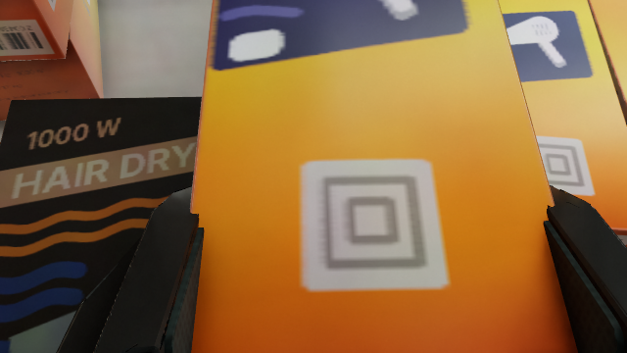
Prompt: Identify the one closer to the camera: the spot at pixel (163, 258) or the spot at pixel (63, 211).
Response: the spot at pixel (163, 258)

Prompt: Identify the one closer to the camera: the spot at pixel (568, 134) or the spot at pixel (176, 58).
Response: the spot at pixel (568, 134)

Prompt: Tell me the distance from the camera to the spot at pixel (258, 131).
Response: 8.0 centimeters

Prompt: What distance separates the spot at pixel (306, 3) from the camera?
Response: 9.3 centimeters

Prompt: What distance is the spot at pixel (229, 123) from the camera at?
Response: 8.1 centimeters

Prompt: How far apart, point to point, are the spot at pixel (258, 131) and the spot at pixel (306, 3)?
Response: 3.0 centimeters

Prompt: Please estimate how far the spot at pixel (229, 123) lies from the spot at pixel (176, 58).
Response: 24.4 centimeters

